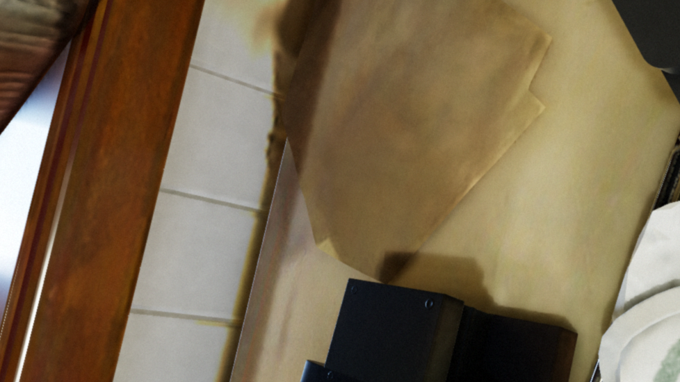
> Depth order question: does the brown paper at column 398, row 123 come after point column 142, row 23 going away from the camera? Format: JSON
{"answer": true}
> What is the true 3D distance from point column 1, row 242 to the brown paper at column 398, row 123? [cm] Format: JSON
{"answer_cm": 18.5}
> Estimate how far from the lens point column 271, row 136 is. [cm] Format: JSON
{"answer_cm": 47.8}
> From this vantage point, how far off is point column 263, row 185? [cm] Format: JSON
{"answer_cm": 47.8}
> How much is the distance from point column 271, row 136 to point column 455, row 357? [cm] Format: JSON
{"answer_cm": 27.6}
